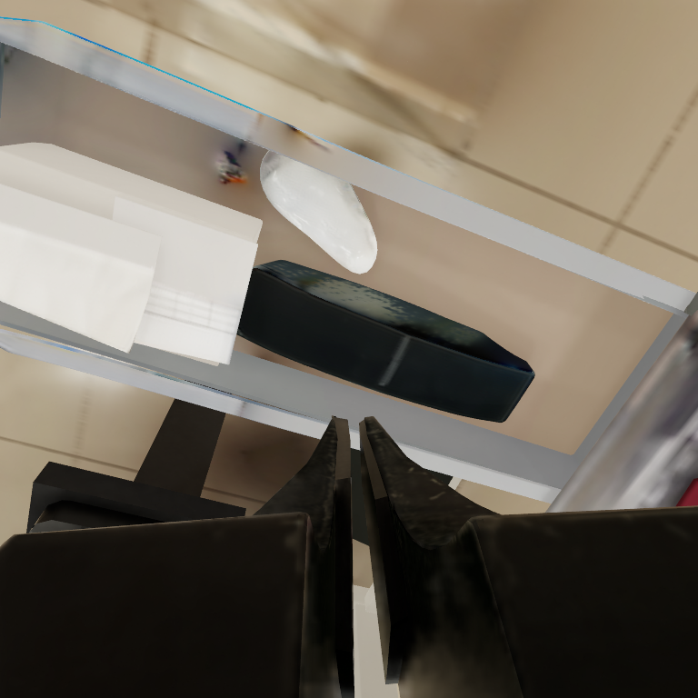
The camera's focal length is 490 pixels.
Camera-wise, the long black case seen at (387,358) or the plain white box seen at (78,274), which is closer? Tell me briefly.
The plain white box, I think.
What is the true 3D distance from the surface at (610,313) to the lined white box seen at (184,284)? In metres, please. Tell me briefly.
About 0.210 metres apart.
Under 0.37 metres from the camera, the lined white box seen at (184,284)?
Yes.
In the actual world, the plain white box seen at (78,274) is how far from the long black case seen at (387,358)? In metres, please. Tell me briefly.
Roughly 0.135 metres in a straight line.
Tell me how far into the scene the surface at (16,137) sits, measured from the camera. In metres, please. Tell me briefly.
Close to 0.190 metres.
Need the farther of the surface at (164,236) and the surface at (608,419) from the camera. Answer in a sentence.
The surface at (608,419) is further.
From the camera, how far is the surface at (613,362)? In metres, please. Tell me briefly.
Approximately 0.268 metres.
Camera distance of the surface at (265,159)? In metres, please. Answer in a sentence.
The surface at (265,159) sits about 0.205 metres away.
